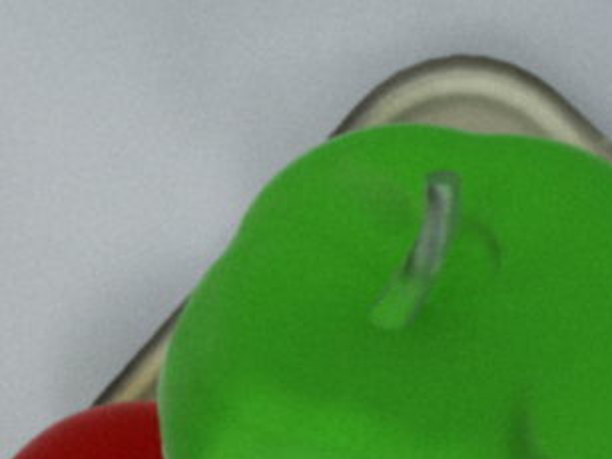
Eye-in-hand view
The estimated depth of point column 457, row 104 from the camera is 5.6 inches.
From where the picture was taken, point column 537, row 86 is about 5.0 inches away.
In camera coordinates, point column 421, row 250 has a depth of 3.8 inches.
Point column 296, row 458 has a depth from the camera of 3.5 inches.
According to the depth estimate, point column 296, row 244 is 4.4 inches from the camera.
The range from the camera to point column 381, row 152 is 4.7 inches.
